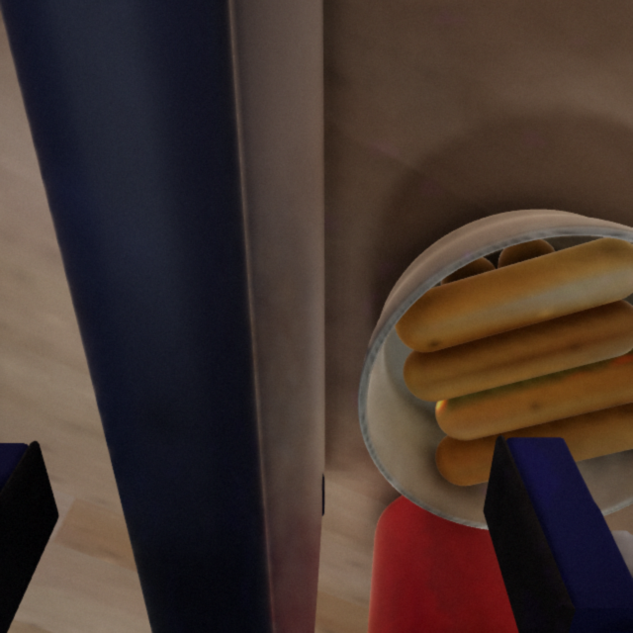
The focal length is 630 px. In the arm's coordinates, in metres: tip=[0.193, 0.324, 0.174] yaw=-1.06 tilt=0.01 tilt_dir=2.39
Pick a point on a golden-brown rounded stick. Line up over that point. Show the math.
Golden-brown rounded stick: pixel (593, 261)
Going straight down, the gripper lands at: (293, 236)
Error right in the image ≈ 0.087 m
Error up in the image ≈ 0.008 m, ignoring height (the point only appears below the landing spot because of the viewpoint)
Image right, in the arm's axes = (cos(yaw), sin(yaw)) = (cos(-1.06), sin(-1.06)) = (0.489, -0.872)
Image up, in the arm's axes = (-sin(yaw), cos(yaw)) = (0.872, 0.489)
Move = error right * image right + error up * image up = 0.087 * (0.489, -0.872) + 0.008 * (0.872, 0.489) = (0.050, -0.072) m
New position = tip + move = (0.193, 0.324) + (0.050, -0.072) = (0.243, 0.252) m
Distance to move = sqrt(0.050^2 + (-0.072)^2) = 0.088 m
Lined up before moving (within 0.02 m)? 0.088 >= 0.02, so no
